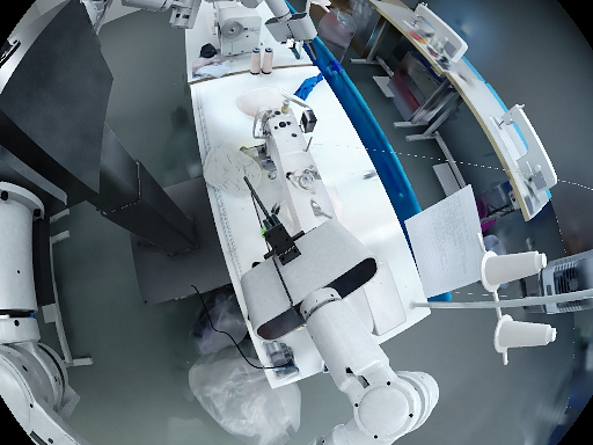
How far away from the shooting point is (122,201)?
47.1cm

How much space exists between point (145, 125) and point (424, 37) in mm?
2317

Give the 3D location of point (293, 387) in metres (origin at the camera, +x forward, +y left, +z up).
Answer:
(0.843, 0.012, -0.708)

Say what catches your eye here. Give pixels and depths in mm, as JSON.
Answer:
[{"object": "white sewing machine", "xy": [308, 206], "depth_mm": 451}, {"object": "blue cloth", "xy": [304, 93], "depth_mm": 797}]

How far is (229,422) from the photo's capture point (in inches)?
29.05

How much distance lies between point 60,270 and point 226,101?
5.588 feet

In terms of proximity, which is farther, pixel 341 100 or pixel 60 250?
pixel 60 250

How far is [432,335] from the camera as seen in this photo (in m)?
1.401

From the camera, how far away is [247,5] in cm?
44.2

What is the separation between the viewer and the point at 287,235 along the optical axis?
0.292 m

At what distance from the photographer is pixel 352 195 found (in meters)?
0.722

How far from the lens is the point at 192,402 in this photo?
1050mm

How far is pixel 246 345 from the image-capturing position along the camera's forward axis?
106.8cm

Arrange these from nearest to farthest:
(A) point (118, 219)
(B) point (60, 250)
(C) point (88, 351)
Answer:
(A) point (118, 219) → (C) point (88, 351) → (B) point (60, 250)

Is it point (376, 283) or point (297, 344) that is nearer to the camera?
point (376, 283)

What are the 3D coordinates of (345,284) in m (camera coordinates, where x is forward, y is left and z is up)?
(0.253, -0.055, -0.069)

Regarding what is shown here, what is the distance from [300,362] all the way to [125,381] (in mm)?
1364

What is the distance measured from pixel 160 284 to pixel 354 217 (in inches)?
36.55
